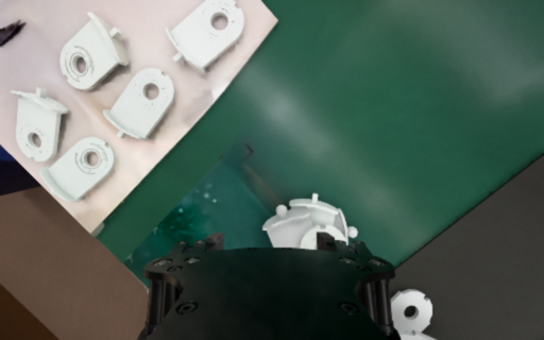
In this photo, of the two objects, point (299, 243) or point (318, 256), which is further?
point (299, 243)

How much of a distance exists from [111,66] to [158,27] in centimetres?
7.4

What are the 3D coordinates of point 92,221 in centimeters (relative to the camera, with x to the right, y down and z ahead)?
(-25.1, 7.2, 24.5)

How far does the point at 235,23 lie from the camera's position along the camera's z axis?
0.200 m

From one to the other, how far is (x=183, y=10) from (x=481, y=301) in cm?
51.8

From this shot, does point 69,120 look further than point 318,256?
Yes

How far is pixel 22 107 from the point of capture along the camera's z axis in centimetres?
22.1

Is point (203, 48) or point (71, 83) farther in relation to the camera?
point (71, 83)

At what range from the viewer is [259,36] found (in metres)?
0.206

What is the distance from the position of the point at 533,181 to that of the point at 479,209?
2.59 inches

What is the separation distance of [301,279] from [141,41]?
0.302m

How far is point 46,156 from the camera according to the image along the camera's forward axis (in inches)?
9.12

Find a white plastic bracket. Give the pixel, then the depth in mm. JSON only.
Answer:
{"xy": [284, 226], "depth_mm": 207}

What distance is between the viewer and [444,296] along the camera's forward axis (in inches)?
8.88

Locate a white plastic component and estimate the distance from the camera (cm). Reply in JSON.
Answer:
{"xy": [107, 52], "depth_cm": 20.6}

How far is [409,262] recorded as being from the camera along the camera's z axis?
0.733ft

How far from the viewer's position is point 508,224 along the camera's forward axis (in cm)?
21.1

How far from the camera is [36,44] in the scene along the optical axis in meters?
0.222

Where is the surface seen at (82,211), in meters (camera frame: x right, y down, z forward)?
(-0.265, 0.059, 0.244)
